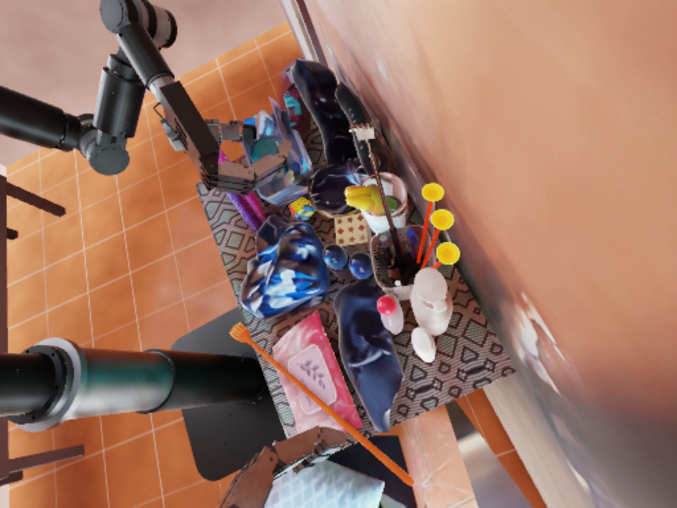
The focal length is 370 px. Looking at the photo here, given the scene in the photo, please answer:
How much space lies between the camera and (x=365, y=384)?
0.561m

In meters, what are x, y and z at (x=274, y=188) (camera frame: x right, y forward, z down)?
(-0.134, 0.775, -0.137)

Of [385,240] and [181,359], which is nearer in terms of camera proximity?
[385,240]

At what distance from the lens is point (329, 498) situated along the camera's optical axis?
1009mm

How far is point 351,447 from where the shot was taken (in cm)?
124.1

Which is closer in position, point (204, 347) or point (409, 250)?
point (409, 250)

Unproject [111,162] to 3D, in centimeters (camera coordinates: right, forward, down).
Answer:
(-46.4, 75.6, -18.8)

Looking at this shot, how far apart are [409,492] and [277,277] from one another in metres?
0.956

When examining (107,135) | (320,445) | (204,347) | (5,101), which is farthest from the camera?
(204,347)

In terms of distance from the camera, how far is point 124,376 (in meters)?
0.783

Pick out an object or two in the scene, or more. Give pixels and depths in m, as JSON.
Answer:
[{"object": "dark blue pouch", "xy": [370, 369], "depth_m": 0.557}, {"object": "pink wipes pack", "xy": [300, 356], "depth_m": 0.618}]

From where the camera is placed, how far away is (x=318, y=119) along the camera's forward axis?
26.71 inches

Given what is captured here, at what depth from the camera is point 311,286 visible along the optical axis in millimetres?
653

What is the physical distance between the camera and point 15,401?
0.597 meters

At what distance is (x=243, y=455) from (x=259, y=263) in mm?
1011

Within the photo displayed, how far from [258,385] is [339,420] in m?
0.877

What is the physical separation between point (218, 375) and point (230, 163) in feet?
2.453

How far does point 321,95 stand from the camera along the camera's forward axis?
66.1 centimetres
